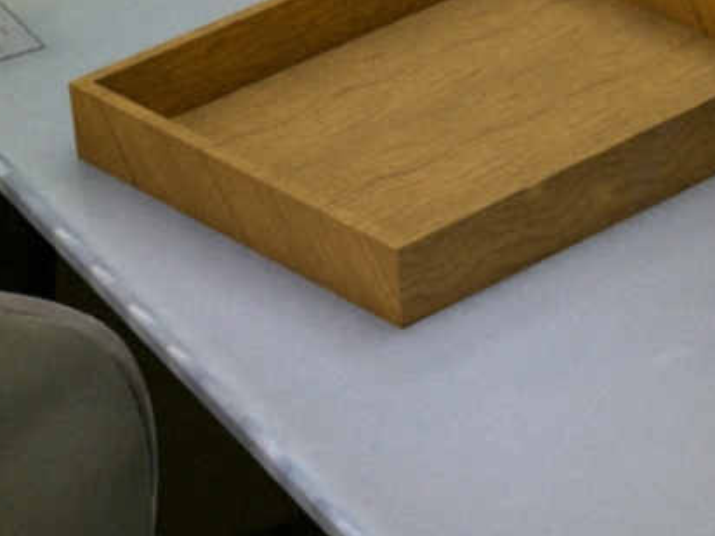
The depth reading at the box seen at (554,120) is 1.69 meters.
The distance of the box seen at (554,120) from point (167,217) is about 0.19 meters.
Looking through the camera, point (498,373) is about 1.51 meters away.
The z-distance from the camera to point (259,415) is 1.49 meters.
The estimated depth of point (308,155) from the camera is 1.68 meters.
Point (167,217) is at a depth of 1.65 meters.
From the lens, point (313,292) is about 1.58 meters away.
